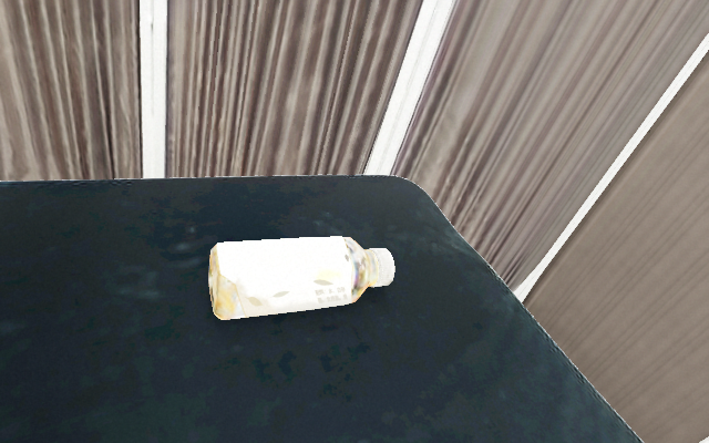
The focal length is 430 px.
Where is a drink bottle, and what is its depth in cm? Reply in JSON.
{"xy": [340, 274], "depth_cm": 40.7}
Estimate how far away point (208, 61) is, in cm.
91.2
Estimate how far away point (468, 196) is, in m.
1.01
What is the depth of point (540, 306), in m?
1.24
